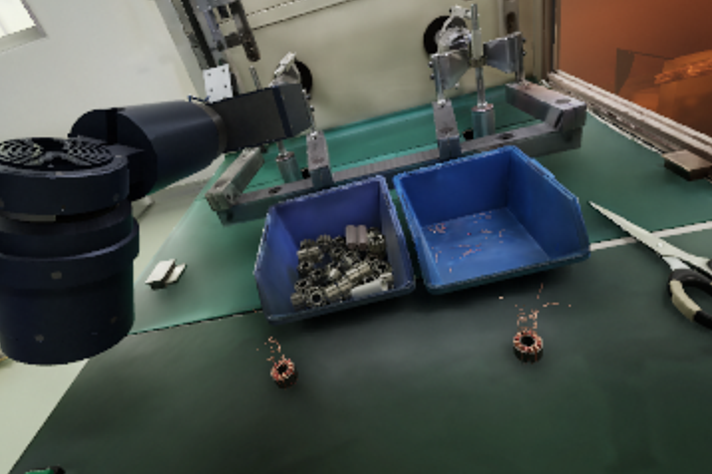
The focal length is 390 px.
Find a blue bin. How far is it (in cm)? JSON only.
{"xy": [281, 228], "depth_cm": 39.6}
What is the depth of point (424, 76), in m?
0.691
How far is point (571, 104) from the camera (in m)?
0.392
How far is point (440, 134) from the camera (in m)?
0.415
